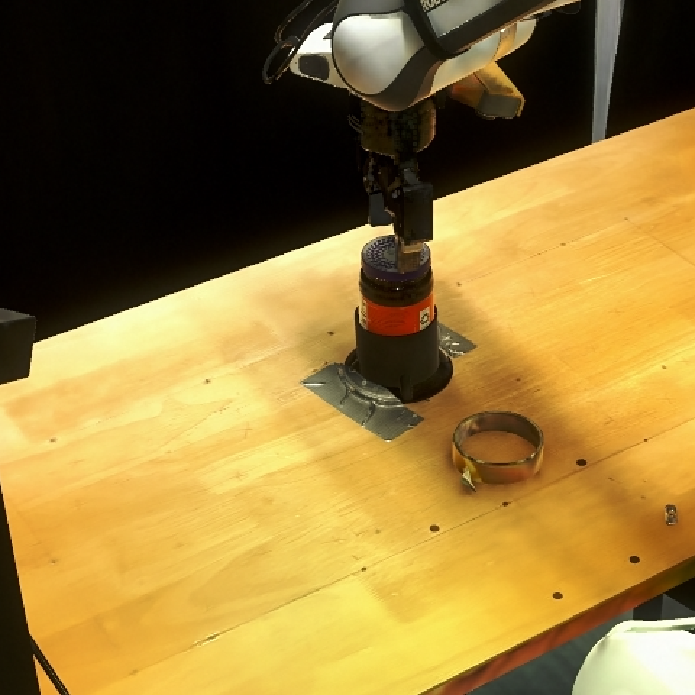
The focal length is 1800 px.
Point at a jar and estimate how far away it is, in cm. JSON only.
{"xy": [377, 314], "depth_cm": 166.6}
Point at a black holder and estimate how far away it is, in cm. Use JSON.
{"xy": [411, 378], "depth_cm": 170.4}
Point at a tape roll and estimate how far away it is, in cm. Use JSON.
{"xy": [514, 475], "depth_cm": 160.6}
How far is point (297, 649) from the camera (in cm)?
144.8
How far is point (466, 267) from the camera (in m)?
1.887
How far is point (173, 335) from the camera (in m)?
1.786
